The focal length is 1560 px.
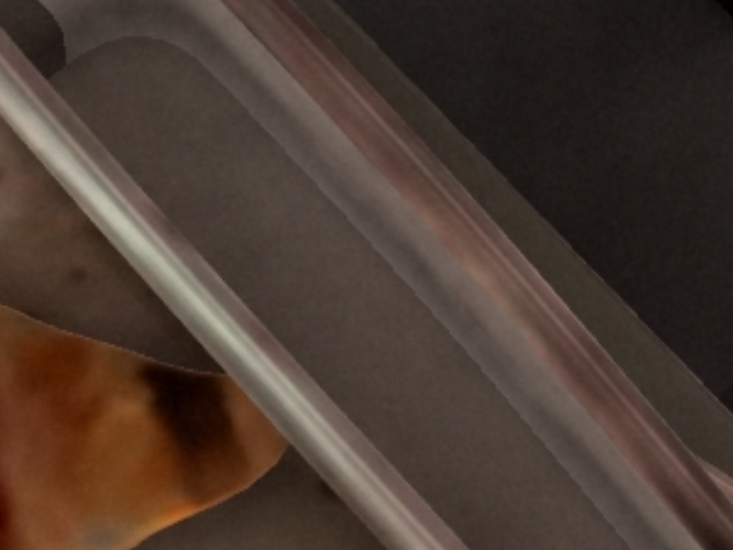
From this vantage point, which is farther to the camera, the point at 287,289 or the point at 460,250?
the point at 287,289

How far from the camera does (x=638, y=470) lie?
22.4cm

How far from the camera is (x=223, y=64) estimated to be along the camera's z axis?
0.296 meters

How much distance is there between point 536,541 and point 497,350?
0.035m

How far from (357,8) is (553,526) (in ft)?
2.974

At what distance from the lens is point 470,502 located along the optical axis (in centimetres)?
28.0

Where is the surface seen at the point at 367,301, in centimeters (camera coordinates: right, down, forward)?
(0.0, 0.5, 28.7)

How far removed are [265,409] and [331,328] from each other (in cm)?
9.9

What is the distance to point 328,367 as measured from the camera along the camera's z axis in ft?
0.941

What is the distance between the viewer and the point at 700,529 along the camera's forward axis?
0.220 metres

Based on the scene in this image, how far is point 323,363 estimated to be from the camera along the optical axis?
28.7cm

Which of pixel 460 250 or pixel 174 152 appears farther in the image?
pixel 174 152

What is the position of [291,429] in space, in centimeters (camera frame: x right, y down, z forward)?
(-0.9, 1.8, 18.7)

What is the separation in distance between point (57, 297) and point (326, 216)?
0.228ft

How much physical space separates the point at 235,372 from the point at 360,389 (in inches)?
3.86

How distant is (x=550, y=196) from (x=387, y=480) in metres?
0.941

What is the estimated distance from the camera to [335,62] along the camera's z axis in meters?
0.236

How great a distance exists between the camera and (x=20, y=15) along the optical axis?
0.944ft

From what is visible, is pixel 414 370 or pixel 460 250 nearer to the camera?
pixel 460 250

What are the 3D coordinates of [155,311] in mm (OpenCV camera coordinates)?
(-31, 5, 231)

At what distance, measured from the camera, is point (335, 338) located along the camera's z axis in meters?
0.287
